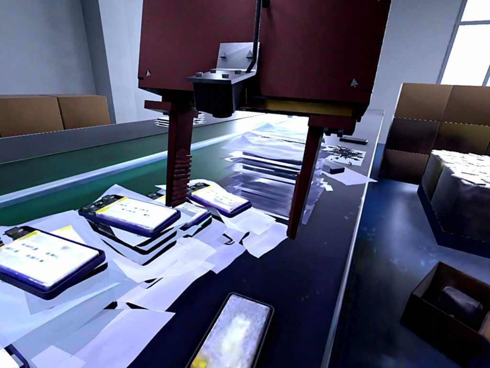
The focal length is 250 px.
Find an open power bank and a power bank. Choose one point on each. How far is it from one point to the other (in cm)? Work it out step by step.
Open power bank: at (42, 259), depth ≈ 25.4 cm
Power bank: at (238, 328), depth ≈ 28.8 cm
Difference across the image ≈ 21.9 cm
Depth difference = 28.8 - 25.4 = 3.4 cm
Total distance = √(difference across the image² + depth difference²) = √(21.9² + 3.4²) = 22.2 cm
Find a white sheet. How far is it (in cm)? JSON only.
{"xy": [183, 261], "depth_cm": 32.9}
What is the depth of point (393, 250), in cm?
167.1
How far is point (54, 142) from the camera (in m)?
1.067
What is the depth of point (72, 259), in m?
0.255
